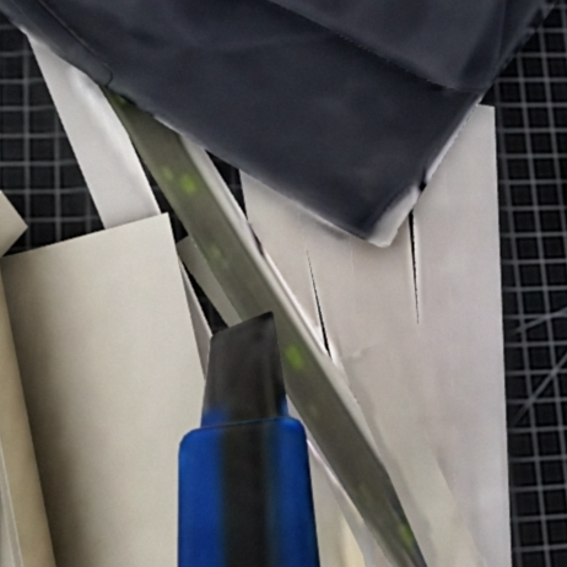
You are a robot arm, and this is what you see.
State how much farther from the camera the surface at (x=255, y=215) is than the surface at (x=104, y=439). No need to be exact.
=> 3 cm
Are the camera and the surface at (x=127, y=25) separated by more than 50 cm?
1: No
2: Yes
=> 1
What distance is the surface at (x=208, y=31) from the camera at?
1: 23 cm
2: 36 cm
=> 1
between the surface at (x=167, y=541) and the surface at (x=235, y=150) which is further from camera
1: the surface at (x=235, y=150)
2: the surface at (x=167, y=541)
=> 1
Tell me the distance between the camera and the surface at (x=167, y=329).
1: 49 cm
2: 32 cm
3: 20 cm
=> 3
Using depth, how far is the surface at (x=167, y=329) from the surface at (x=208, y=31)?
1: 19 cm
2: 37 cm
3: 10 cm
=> 3
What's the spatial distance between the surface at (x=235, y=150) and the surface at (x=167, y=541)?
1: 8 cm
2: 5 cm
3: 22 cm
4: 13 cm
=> 4
